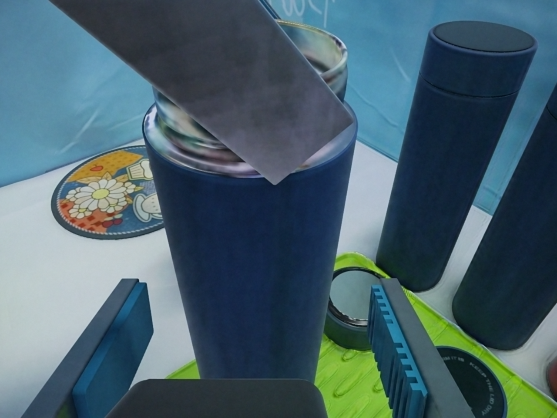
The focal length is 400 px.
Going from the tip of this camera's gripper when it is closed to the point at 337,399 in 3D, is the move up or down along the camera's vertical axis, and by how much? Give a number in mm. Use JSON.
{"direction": "down", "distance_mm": 105}

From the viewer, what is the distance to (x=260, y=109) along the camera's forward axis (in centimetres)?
7.6

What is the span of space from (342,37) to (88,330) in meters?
0.501

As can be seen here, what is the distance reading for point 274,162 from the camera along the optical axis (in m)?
0.086

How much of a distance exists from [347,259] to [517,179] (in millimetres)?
178

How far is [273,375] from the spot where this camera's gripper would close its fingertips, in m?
0.041

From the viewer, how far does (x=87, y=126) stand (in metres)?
0.505

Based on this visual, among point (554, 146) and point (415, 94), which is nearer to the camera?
point (554, 146)

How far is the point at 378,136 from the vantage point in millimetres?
546

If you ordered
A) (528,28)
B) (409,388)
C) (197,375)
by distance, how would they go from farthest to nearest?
(528,28)
(197,375)
(409,388)

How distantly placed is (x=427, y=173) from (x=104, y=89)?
403mm

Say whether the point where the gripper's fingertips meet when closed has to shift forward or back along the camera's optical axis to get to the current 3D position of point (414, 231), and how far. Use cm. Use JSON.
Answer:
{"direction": "forward", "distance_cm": 18.1}

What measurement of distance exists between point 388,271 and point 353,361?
92 mm

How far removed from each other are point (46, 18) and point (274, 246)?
44.3 centimetres

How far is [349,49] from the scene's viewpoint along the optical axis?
0.517 meters

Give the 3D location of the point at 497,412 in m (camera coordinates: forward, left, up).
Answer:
(0.253, -0.140, -0.130)

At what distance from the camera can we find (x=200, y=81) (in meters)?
0.070

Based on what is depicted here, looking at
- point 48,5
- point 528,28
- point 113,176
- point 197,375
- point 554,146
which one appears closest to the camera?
point 554,146

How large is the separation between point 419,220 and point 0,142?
0.462 metres

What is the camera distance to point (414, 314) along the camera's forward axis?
11.6 cm

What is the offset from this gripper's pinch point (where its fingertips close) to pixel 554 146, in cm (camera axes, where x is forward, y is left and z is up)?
(8.0, -15.9, 6.9)

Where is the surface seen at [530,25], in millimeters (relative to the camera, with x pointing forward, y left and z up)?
(350, -223, 162)

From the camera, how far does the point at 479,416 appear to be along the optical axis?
0.823ft

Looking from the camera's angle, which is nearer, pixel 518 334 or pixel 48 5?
pixel 518 334

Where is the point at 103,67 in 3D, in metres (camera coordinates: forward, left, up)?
(0.476, 0.210, 0.170)

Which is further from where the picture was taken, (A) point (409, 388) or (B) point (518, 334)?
(B) point (518, 334)

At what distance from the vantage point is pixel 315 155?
100 mm
